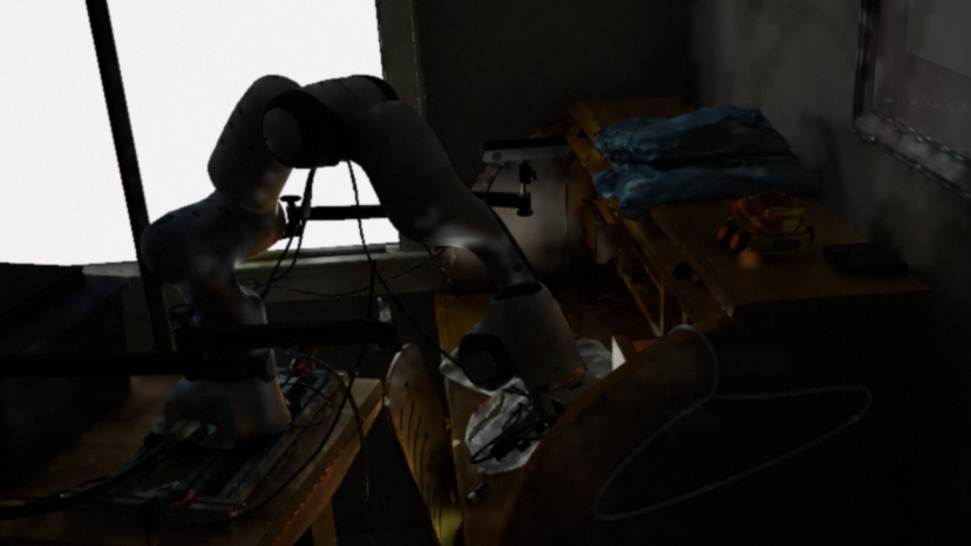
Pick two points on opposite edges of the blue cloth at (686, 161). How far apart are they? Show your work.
Real size ~ 31.9 cm
Opposite edges: (594, 174), (790, 147)
Apparent size = sqrt((790 - 594)**2 + (174 - 147)**2) = 198 px
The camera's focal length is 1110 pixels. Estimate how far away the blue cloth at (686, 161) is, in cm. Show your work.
Depth = focal length * real size / apparent size = 1110 * 31.9 / 198 = 178.8 cm
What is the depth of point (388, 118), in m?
1.451
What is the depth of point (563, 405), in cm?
142.7
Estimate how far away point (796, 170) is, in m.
1.708
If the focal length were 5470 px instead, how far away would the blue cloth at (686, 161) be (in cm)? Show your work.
Depth = focal length * real size / apparent size = 5470 * 31.9 / 198 = 881.3 cm
